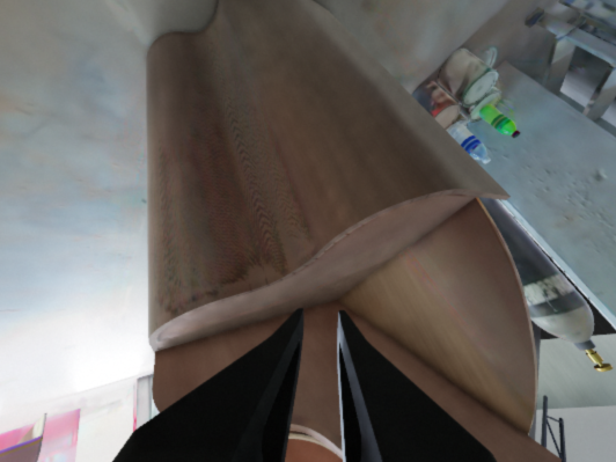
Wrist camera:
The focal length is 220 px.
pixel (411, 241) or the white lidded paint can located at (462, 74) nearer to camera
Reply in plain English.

Pixel (411, 241), it seems.

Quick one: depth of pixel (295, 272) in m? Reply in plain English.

Somewhere near 0.299 m.

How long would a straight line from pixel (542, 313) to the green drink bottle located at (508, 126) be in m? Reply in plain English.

0.877 m or so.

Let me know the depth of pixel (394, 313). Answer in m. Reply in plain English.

Pixel (394, 313) sits about 0.421 m away.

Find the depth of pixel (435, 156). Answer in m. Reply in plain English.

Looks like 0.282 m.

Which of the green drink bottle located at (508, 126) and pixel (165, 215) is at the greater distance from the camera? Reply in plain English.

The green drink bottle located at (508, 126).

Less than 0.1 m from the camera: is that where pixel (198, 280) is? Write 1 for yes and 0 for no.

0

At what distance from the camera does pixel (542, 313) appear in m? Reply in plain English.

Estimated at 0.931 m.

